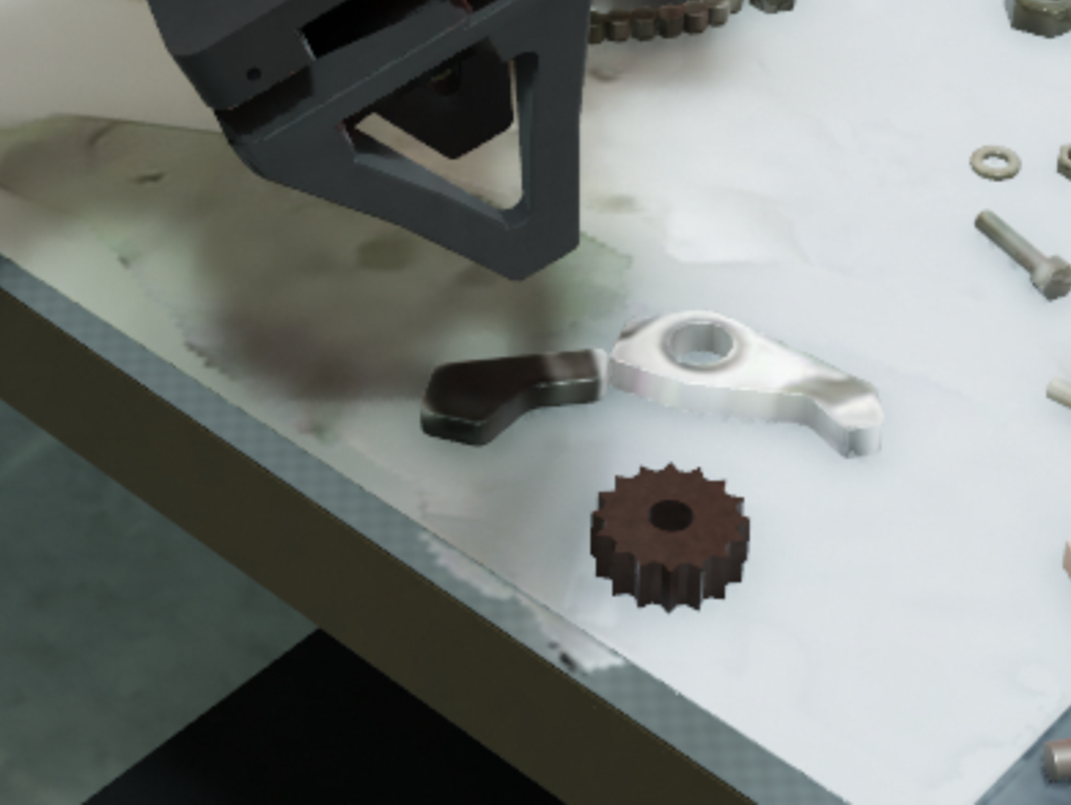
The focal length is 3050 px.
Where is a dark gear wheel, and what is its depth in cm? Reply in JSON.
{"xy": [657, 537], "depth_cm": 60.9}
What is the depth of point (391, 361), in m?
0.672
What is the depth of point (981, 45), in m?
0.761
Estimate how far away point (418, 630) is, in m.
0.633
